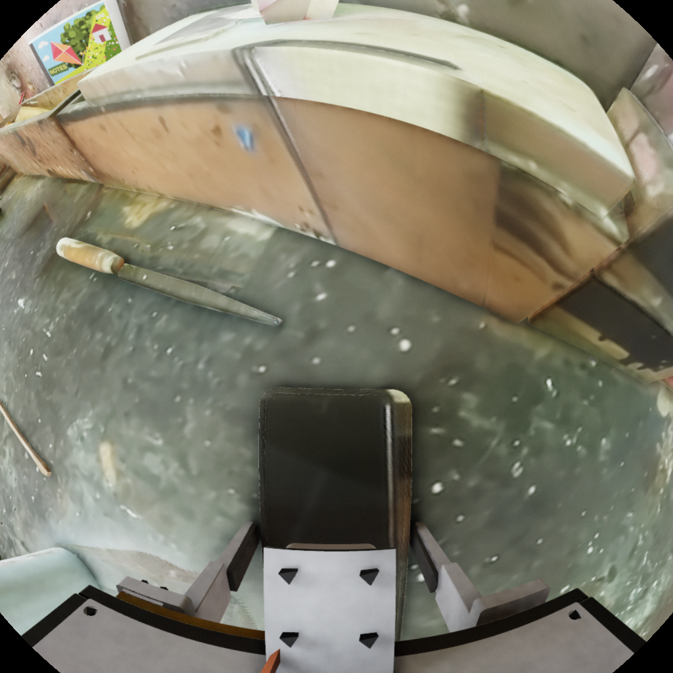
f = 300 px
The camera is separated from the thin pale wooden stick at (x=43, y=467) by 13 cm.
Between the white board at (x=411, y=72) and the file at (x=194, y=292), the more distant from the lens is the file.
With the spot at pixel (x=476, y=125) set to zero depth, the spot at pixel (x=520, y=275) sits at 6 cm.
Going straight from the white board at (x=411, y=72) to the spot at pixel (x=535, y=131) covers 4 cm.
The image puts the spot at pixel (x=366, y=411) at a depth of 15 cm.
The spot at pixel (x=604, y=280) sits 11 cm from the camera.
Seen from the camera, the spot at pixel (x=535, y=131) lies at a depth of 7 cm.
